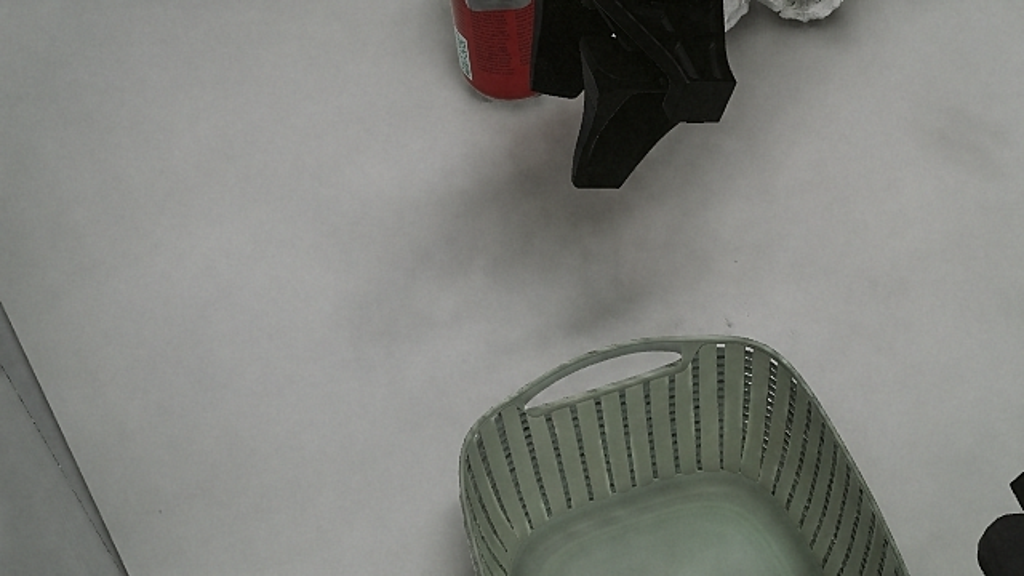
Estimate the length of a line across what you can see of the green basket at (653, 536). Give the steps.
Physical size ~ 15.7 cm
Edges: (460, 455), (850, 455)
Apparent size = 850 - 460 = 390 px
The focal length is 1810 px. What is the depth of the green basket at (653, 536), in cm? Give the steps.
Depth = focal length * physical size / apparent size = 1810 * 15.7 / 390 = 72.9 cm
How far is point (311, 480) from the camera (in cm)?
83.8
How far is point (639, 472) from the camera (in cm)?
80.2
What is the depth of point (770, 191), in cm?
91.3
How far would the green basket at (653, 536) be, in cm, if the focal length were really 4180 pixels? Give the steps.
Depth = focal length * physical size / apparent size = 4180 * 15.7 / 390 = 168.3 cm
